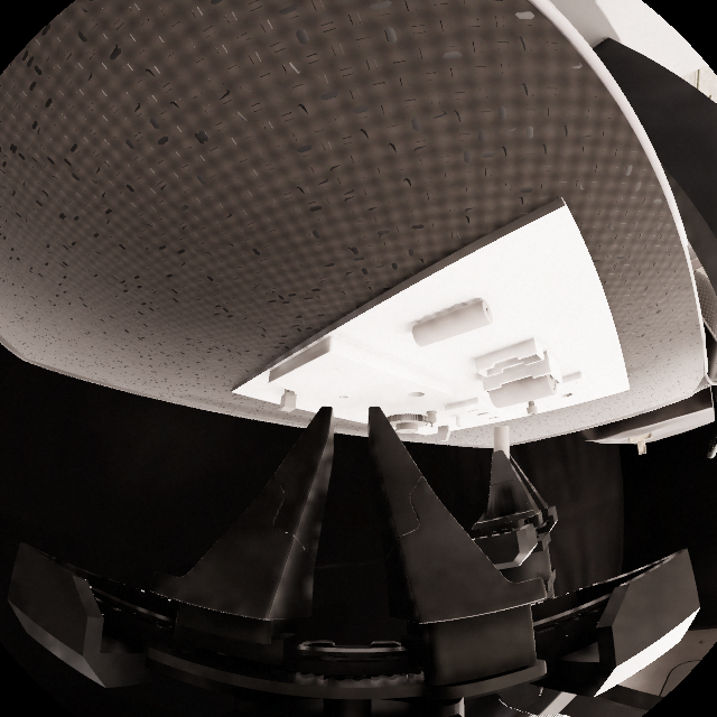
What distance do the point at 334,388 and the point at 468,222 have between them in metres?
0.201

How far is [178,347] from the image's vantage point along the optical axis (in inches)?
10.62

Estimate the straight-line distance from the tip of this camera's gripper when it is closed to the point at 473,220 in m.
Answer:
0.098

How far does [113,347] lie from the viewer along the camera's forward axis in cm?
27.5

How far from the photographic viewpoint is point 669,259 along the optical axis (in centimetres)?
11.7

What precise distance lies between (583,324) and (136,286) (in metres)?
0.316

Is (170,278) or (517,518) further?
(517,518)

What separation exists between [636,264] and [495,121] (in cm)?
13.0

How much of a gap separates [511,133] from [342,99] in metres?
0.060

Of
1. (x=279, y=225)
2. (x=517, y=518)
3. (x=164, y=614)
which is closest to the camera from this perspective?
(x=164, y=614)

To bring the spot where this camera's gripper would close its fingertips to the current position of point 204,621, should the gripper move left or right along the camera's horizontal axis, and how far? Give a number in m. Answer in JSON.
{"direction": "left", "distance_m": 0.033}

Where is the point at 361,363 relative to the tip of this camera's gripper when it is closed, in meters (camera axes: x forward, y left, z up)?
(0.123, -0.005, 0.015)

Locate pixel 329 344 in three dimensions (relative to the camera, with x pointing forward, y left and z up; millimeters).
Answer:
(219, 20, 10)

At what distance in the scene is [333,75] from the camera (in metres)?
0.070

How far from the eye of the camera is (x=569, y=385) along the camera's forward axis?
11.25 inches

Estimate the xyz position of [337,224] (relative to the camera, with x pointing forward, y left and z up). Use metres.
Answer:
(0.136, 0.010, 0.061)

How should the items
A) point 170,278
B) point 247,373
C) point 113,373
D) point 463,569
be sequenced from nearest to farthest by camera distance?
point 463,569
point 170,278
point 247,373
point 113,373

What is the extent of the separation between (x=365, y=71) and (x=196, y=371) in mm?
339

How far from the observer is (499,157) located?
9.3 cm

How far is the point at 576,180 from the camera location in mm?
94

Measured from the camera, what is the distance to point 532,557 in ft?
0.682

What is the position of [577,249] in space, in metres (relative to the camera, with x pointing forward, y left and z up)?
(0.123, -0.108, 0.054)

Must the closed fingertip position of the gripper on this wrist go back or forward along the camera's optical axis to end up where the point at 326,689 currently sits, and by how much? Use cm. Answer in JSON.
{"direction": "back", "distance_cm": 7.3}

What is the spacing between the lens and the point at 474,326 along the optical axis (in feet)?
0.566

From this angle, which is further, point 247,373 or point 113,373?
point 113,373

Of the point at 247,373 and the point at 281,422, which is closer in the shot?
the point at 247,373
